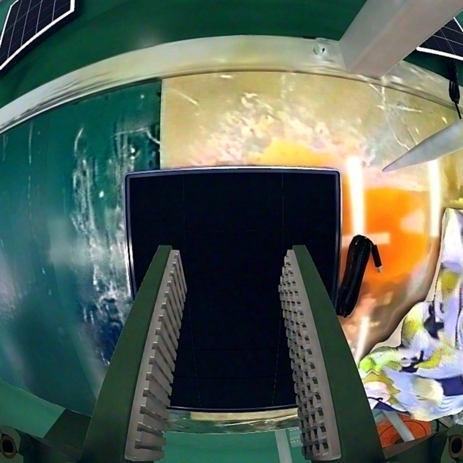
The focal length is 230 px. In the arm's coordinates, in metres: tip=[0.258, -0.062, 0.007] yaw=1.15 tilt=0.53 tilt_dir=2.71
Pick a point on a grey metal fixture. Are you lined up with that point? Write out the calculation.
Grey metal fixture: at (451, 138)
Going straight down, the gripper lands at: (231, 243)
Gap right in the image ≈ 0.099 m
Gap up in the image ≈ 0.058 m
Image right, in the arm's axes = (cos(yaw), sin(yaw)) = (cos(1.15), sin(1.15)) = (0.408, 0.913)
Image up, in the arm's axes = (-sin(yaw), cos(yaw)) = (-0.913, 0.408)
Move = gap right · image right + gap up · image up = 0.099 · (0.408, 0.913) + 0.058 · (-0.913, 0.408) = (-0.013, 0.114) m
New position = tip + move = (0.258, -0.062) + (-0.013, 0.114) = (0.245, 0.052) m
Length of the move = √((-0.013)² + 0.114²) = 0.115 m
Lined up (within 0.02 m)? 0.115 ≥ 0.02, so no
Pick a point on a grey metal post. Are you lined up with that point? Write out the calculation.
Grey metal post: at (378, 50)
Going straight down, the gripper lands at: (231, 243)
Gap right in the image ≈ 0.107 m
Gap up in the image ≈ 0.144 m
Image right, in the arm's axes = (cos(yaw), sin(yaw)) = (cos(1.15), sin(1.15)) = (0.408, 0.913)
Image up, in the arm's axes = (-sin(yaw), cos(yaw)) = (-0.913, 0.408)
Move = gap right · image right + gap up · image up = 0.107 · (0.408, 0.913) + 0.144 · (-0.913, 0.408) = (-0.088, 0.156) m
New position = tip + move = (0.258, -0.062) + (-0.088, 0.156) = (0.170, 0.094) m
Length of the move = √((-0.088)² + 0.156²) = 0.179 m
Lined up (within 0.02 m)? 0.179 ≥ 0.02, so no
